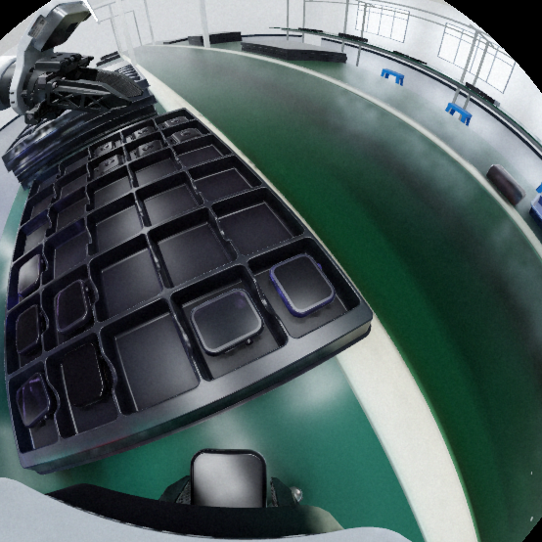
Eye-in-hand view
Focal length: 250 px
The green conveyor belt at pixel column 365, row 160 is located 38 cm from the end effector's fingertips.
